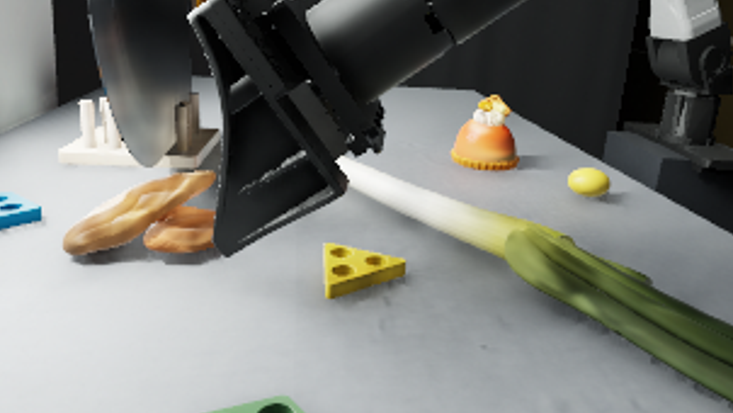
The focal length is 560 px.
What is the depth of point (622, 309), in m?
0.269
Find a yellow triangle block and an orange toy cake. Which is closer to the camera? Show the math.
Yellow triangle block: at (343, 263), depth ≈ 30.1 cm
Orange toy cake: at (484, 132), depth ≈ 52.3 cm
Compare the depths: 30.1 < 52.3
Closer: yellow triangle block
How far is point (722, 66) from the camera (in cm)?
64.9
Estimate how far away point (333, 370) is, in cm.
22.8
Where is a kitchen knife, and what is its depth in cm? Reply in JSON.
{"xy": [129, 27], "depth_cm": 34.4}
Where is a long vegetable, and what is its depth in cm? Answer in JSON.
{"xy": [724, 368], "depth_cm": 23.2}
